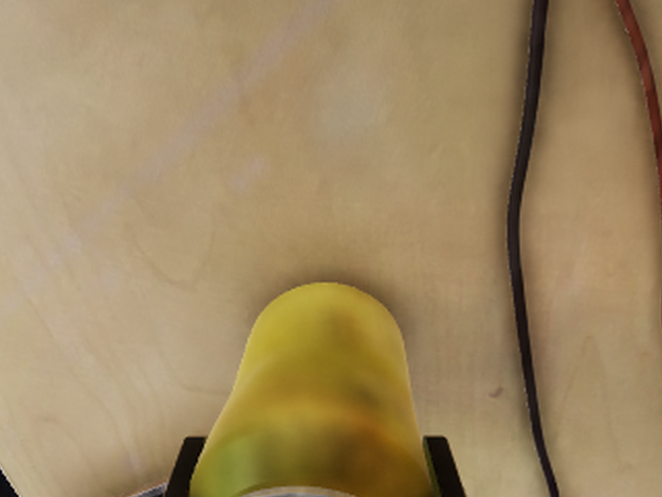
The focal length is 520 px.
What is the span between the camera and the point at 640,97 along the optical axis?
20.7cm

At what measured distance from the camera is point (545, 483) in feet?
0.826

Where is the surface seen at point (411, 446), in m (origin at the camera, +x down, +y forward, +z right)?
(0.052, 0.124, 0.020)

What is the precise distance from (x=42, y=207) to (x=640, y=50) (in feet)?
0.720

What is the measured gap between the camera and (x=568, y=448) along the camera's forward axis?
9.69 inches

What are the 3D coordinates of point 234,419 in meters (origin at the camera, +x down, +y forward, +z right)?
(0.045, 0.124, -0.024)

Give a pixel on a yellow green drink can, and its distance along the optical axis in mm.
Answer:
(287, 473), 105 mm

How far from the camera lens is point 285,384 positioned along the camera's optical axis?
0.437ft

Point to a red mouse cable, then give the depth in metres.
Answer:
(660,159), 0.207 metres

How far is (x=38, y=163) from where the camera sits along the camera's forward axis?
0.683 feet

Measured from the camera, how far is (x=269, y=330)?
182 millimetres

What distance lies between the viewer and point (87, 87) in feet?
0.664

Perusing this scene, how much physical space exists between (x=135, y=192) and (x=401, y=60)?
0.353 ft

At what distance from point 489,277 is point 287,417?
0.133 m

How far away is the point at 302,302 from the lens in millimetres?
192
